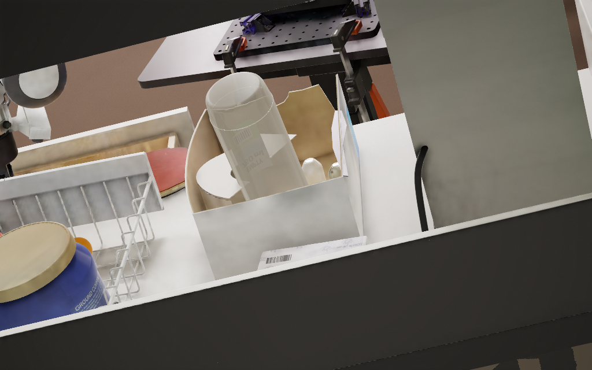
Which one is more in the foreground, the white dish holder at pixel (x=125, y=183) or the black power cord at pixel (x=420, y=162)?

the black power cord

From the spot at pixel (x=97, y=261), how far is the spot at pixel (x=462, y=192) (feet)?

2.0 feet

Camera distance of the bottle at pixel (x=264, y=136) (feet)?

7.2 feet

So how far away from us is the spot at pixel (x=97, y=261) in this picture (feet)?

8.0 feet

